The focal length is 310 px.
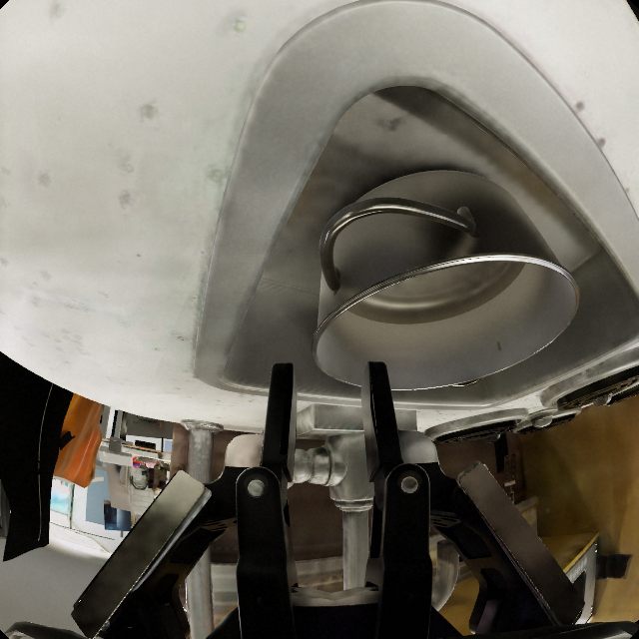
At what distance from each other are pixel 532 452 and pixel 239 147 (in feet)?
2.202

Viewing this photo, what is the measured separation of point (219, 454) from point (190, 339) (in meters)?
0.236

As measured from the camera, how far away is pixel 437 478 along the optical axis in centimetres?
7.5

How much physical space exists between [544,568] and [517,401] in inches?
9.52

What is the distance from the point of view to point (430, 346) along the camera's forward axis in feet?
0.649

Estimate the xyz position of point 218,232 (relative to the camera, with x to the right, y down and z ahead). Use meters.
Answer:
(-0.022, -0.019, 0.063)

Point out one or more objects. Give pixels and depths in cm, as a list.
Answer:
- silver pot [401, 305]: 20.9 cm

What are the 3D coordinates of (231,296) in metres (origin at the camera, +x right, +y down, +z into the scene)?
(-0.025, -0.007, 0.085)

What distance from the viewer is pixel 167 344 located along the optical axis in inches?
4.67

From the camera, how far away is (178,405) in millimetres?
219

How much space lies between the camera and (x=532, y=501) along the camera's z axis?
41.4cm

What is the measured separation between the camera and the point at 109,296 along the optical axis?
0.281ft

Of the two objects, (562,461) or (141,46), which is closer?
(141,46)

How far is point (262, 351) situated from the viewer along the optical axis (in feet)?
0.571

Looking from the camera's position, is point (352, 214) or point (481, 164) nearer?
point (352, 214)

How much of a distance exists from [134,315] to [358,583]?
226 millimetres

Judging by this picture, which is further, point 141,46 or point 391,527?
point 391,527

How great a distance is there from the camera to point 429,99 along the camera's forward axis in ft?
0.296
